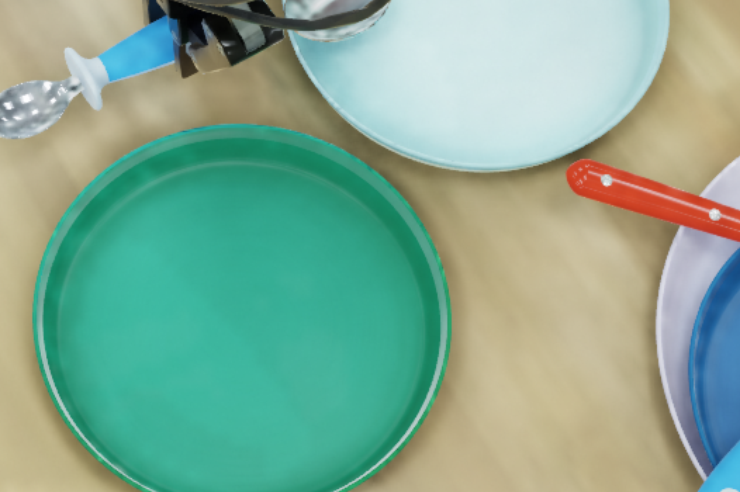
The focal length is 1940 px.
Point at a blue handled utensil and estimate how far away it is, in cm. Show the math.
Position in the image: (37, 113)
Edge pixels: (67, 47), (90, 105)
Size in the image = sqrt((90 - 67)^2 + (105 - 47)^2) = 62 px
Actual size ≈ 2.9 cm
Distance from the camera = focal length * actual size / size in the image = 1940 * 2.9 / 62 = 90.7 cm
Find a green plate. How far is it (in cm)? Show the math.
Position in the image: (244, 290)
Edge pixels: (32, 320), (451, 320)
Size in the image = 451 - 32 = 419 px
Actual size ≈ 18.6 cm
Distance from the camera = focal length * actual size / size in the image = 1940 * 18.6 / 419 = 86.1 cm
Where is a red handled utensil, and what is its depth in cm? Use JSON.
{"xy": [583, 180], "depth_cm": 86.0}
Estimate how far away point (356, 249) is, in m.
0.89
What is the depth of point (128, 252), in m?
0.89
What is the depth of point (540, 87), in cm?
93.0
